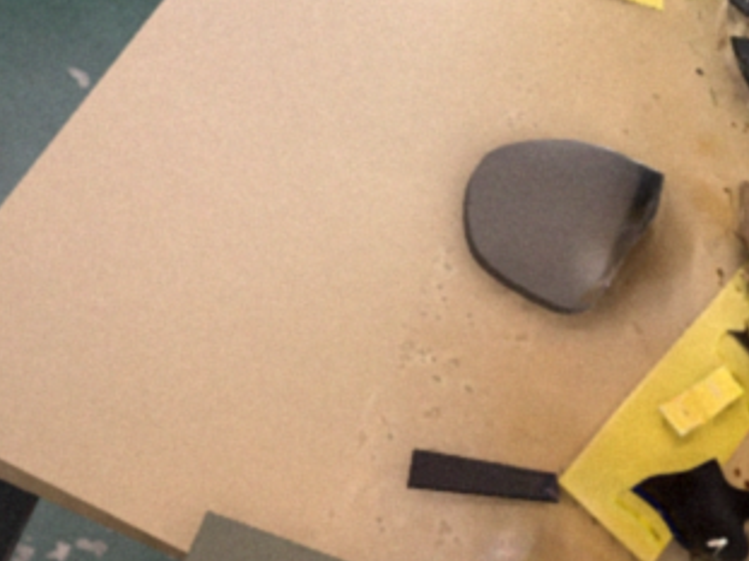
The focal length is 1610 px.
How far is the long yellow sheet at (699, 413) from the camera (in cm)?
93.2
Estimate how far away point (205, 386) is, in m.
0.787
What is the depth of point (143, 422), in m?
0.758
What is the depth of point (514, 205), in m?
0.944
